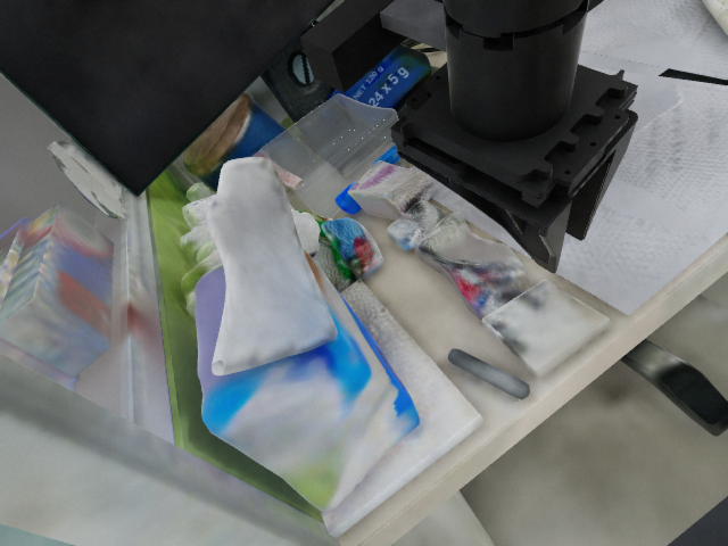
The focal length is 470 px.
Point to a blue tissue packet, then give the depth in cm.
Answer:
(298, 394), 23.8 cm

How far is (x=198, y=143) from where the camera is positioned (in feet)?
2.043

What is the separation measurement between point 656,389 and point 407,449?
86.9 cm

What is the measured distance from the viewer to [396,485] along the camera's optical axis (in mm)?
302

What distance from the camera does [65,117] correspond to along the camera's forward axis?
411 mm

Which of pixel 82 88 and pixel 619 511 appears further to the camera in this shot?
pixel 619 511

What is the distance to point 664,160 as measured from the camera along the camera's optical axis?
36.3 centimetres

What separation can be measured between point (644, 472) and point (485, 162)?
91.0 cm

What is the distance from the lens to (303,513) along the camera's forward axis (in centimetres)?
28.9

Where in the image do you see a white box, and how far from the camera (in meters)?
(562, 329), 0.309 meters

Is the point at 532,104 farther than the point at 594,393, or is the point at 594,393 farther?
the point at 594,393

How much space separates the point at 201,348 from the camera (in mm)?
262

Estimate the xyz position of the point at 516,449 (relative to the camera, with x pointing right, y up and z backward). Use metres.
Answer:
(0.329, -0.381, -1.019)

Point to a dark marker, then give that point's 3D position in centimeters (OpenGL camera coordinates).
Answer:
(471, 366), at (7.4, -6.4, -32.5)

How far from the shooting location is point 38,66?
389mm

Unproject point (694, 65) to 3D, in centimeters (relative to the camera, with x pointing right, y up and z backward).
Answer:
(28.8, 18.1, -41.2)

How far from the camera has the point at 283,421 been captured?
9.36 inches

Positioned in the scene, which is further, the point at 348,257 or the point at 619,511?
the point at 619,511

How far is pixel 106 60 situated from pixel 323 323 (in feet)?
1.114

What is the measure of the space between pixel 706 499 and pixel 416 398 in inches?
31.18
